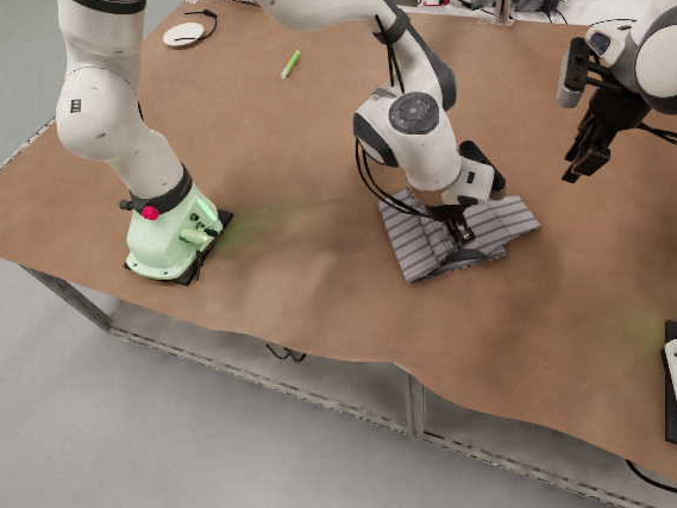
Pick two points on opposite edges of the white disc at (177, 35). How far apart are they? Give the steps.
Physical span ≈ 13.9 cm
Edges: (163, 38), (203, 30)
Apparent span = √((203 - 163)² + (38 - 30)²) = 41 px
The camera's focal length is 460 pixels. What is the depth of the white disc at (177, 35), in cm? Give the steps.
Depth = focal length × physical span / apparent span = 460 × 13.9 / 41 = 156.0 cm
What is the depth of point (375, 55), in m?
1.378
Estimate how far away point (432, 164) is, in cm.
64.7
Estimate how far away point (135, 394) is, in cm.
160.0
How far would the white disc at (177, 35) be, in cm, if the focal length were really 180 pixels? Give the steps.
Depth = focal length × physical span / apparent span = 180 × 13.9 / 41 = 61.0 cm
